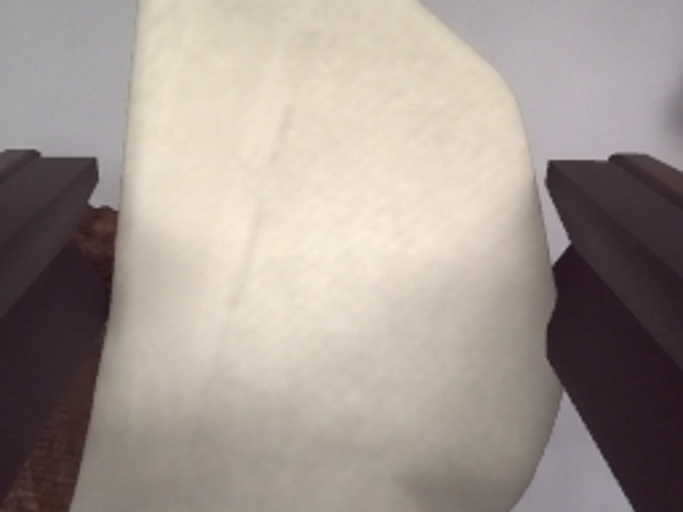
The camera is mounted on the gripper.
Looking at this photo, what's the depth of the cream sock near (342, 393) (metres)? Close to 0.096 metres.
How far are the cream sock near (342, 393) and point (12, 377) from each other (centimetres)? Somewhere around 4.0 centimetres.
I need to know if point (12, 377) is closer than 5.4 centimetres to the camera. No.
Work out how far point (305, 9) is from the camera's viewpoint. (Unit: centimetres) Looks like 10.0 centimetres.
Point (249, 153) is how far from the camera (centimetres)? Point (249, 153) sits about 10.0 centimetres away.
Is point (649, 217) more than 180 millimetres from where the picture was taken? No.
